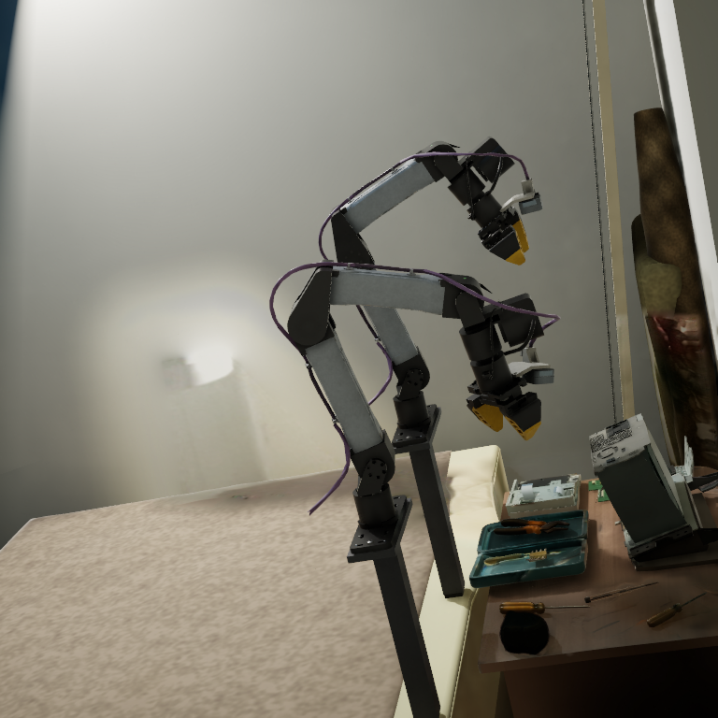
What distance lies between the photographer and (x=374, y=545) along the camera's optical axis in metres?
2.166

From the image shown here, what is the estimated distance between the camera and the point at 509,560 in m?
2.461

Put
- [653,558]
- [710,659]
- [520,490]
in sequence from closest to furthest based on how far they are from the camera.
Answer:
[710,659], [653,558], [520,490]

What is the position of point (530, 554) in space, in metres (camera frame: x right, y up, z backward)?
(0.305, -0.348, -2.409)

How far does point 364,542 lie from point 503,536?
476mm

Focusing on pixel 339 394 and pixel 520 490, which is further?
pixel 520 490

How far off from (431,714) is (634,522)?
1.587 feet

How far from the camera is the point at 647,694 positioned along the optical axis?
214.2 centimetres

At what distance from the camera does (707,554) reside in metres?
2.311

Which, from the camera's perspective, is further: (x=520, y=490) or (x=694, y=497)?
(x=520, y=490)

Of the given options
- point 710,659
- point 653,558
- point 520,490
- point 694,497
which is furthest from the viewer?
point 520,490

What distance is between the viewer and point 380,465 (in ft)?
7.192

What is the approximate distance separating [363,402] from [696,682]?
2.244ft

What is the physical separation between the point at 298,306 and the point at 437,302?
21.7 cm

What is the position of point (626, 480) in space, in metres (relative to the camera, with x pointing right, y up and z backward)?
(0.462, -0.209, -2.337)

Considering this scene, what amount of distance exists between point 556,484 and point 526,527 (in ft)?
0.639

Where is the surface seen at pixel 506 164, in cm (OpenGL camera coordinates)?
(27.9, 36.9, -256.2)

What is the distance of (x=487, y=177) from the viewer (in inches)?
100.99

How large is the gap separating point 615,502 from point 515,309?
48.1 cm

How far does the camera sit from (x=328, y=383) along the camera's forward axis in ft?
7.142

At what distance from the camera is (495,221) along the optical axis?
255.8cm

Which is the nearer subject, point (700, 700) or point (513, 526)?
point (700, 700)

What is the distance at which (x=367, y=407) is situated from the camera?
2201 millimetres
